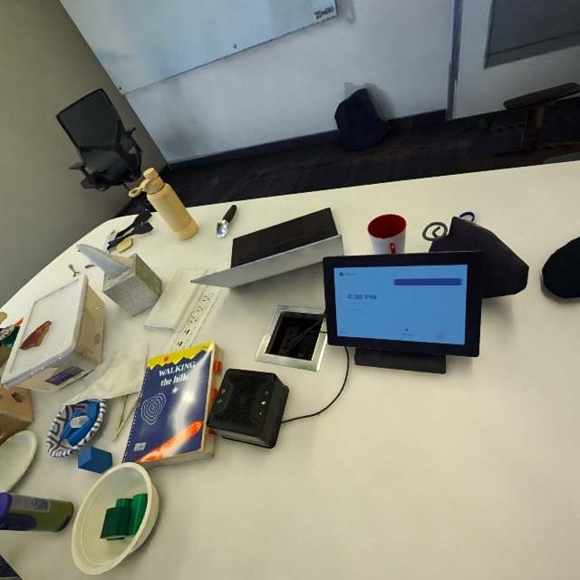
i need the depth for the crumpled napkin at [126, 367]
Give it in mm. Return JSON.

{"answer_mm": 796}

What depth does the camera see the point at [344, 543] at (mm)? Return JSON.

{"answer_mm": 444}

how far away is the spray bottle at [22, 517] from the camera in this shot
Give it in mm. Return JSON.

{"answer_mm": 524}

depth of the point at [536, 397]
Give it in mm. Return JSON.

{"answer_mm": 483}

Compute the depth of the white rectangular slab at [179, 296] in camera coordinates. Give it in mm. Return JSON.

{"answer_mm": 917}

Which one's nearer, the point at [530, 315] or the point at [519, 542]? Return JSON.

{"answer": "point at [519, 542]"}

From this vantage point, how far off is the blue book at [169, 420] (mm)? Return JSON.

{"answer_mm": 619}

